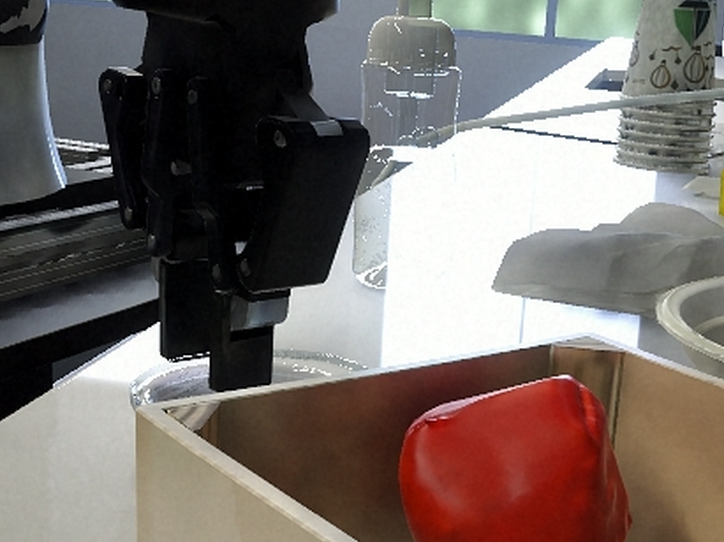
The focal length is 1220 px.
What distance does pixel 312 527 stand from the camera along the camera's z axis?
20.4 centimetres

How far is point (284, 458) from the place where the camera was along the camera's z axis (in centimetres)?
27.7

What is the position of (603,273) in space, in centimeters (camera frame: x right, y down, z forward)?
(12.0, 0.1, 60.1)

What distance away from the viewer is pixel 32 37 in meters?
0.717

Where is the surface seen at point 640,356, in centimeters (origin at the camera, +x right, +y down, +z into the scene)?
(7.1, 2.2, 30.8)

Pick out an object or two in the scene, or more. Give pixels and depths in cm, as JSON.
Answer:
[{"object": "clear pump bottle", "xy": [390, 203], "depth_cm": 59.8}]

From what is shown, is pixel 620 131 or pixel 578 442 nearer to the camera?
pixel 578 442

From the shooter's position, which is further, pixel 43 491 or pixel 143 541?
pixel 43 491

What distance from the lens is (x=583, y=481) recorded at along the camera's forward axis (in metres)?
0.259

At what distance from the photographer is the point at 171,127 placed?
41.5 cm

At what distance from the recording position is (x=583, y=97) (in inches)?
67.16

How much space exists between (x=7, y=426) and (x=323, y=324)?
16.9cm

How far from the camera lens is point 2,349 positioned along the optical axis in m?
0.617

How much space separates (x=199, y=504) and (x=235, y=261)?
16.9cm

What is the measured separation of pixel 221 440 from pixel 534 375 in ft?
0.297

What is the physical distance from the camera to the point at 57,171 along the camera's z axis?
75.1 centimetres

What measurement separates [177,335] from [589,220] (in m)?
0.437
